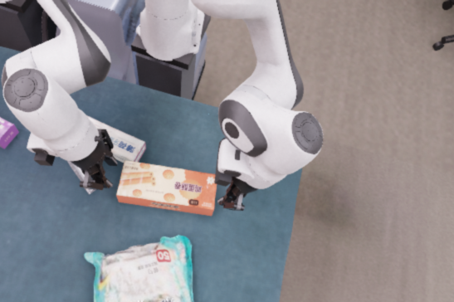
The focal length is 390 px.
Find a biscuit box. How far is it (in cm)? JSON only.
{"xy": [192, 200], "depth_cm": 90.4}
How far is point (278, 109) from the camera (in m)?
0.635
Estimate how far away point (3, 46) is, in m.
1.292
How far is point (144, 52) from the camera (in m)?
1.104
